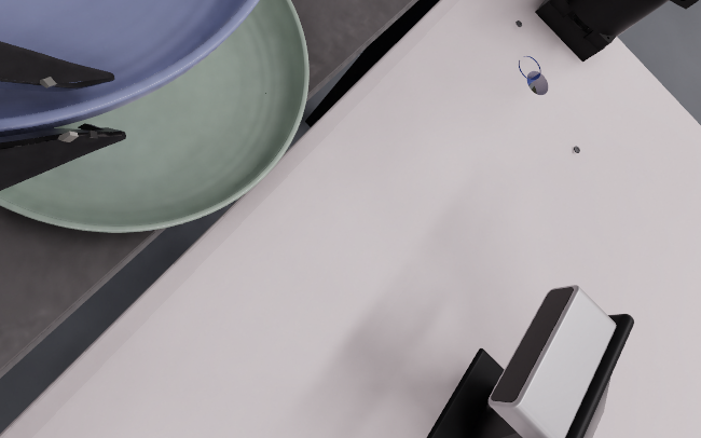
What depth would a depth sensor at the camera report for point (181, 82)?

11.4 inches

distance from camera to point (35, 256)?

9.6 inches

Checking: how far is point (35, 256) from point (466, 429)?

9.5 inches

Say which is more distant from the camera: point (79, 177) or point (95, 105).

point (79, 177)

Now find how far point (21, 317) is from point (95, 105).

6.1 inches

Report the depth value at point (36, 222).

9.7 inches

